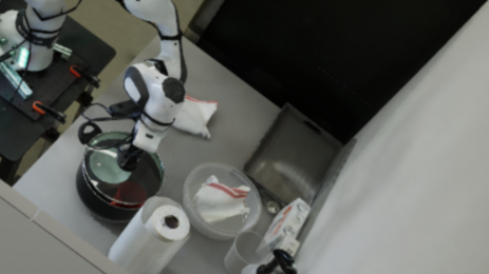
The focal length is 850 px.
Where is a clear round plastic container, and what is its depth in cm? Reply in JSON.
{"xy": [211, 234], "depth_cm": 258.6}
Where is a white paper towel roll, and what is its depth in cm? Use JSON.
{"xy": [134, 249], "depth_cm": 225.6}
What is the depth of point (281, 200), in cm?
279.1
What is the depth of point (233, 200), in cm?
266.0
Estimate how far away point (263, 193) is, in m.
2.806
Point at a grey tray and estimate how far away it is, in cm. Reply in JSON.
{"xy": [302, 173], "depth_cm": 294.8}
